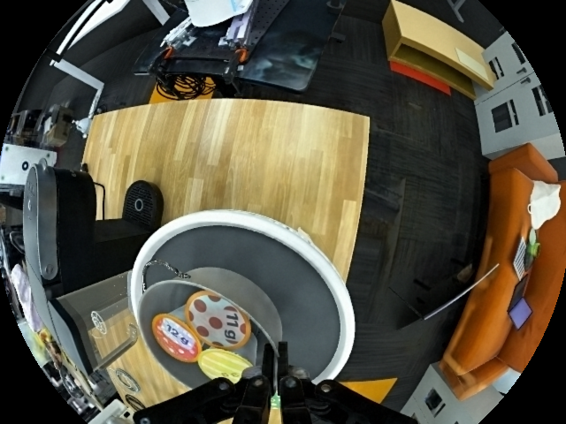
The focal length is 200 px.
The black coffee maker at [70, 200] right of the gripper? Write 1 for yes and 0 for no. 0
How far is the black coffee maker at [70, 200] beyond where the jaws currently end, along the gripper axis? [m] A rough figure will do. 0.04m along the approach axis.
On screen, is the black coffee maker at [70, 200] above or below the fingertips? In the picture, the black coffee maker at [70, 200] is above the fingertips.
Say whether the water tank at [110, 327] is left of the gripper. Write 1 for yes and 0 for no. 1
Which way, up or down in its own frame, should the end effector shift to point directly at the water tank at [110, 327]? It's down.
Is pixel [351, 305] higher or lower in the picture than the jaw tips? In the picture, pixel [351, 305] appears higher than the jaw tips.
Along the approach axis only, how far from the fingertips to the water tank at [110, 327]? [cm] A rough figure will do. About 6cm.
